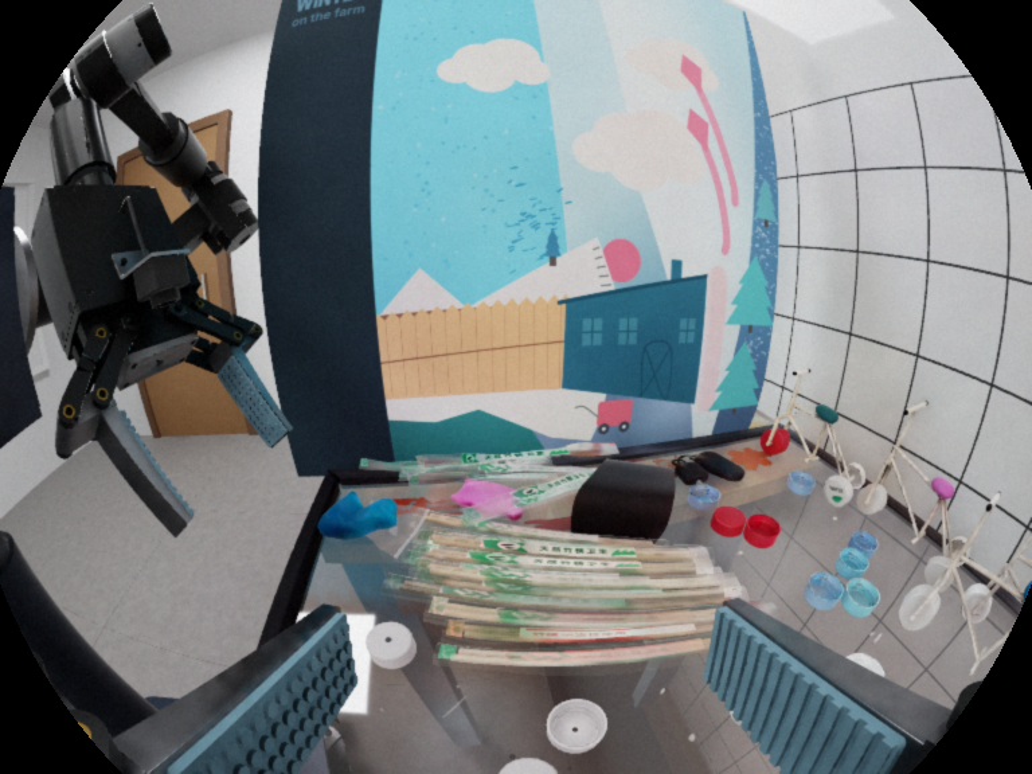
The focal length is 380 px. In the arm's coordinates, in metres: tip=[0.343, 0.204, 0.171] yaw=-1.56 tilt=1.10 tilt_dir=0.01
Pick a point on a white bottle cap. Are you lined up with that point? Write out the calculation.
White bottle cap: at (586, 719)
Where the gripper would land if lowered straight down: (527, 752)
Error right in the picture: about 0.031 m
Error up in the picture: about 0.019 m
Picture right, in the arm's axes = (cos(yaw), sin(yaw)) = (cos(-1.56), sin(-1.56)) = (0.011, -1.000)
Picture up, in the arm's axes = (-sin(yaw), cos(yaw)) = (1.000, 0.011)
Move = error right * picture right + error up * picture up = 0.031 * (0.011, -1.000) + 0.019 * (1.000, 0.011) = (0.019, -0.031) m
New position = tip + move = (0.343, 0.204) + (0.019, -0.031) = (0.362, 0.173) m
Length of the move = sqrt(0.019^2 + (-0.031)^2) = 0.036 m
Lined up (within 0.02 m)? 0.036 >= 0.02, so no
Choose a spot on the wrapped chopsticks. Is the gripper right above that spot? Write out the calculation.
Wrapped chopsticks: at (444, 518)
Where the gripper would land if lowered straight down: (527, 752)
Error right in the picture: about -0.067 m
Error up in the picture: about 0.193 m
Picture right, in the arm's axes = (cos(yaw), sin(yaw)) = (cos(-1.56), sin(-1.56)) = (0.011, -1.000)
Picture up, in the arm's axes = (-sin(yaw), cos(yaw)) = (1.000, 0.011)
Move = error right * picture right + error up * picture up = -0.067 * (0.011, -1.000) + 0.193 * (1.000, 0.011) = (0.192, 0.069) m
New position = tip + move = (0.343, 0.204) + (0.192, 0.069) = (0.535, 0.273) m
Length of the move = sqrt(0.192^2 + 0.069^2) = 0.204 m
Lined up (within 0.02 m)? 0.204 >= 0.02, so no
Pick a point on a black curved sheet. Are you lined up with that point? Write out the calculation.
Black curved sheet: at (647, 495)
Where the gripper would land if lowered straight down: (527, 752)
Error right in the picture: about 0.097 m
Error up in the picture: about 0.174 m
Picture right, in the arm's axes = (cos(yaw), sin(yaw)) = (cos(-1.56), sin(-1.56)) = (0.011, -1.000)
Picture up, in the arm's axes = (-sin(yaw), cos(yaw)) = (1.000, 0.011)
Move = error right * picture right + error up * picture up = 0.097 * (0.011, -1.000) + 0.174 * (1.000, 0.011) = (0.175, -0.095) m
New position = tip + move = (0.343, 0.204) + (0.175, -0.095) = (0.518, 0.109) m
Length of the move = sqrt(0.175^2 + (-0.095)^2) = 0.199 m
Lined up (within 0.02 m)? 0.199 >= 0.02, so no
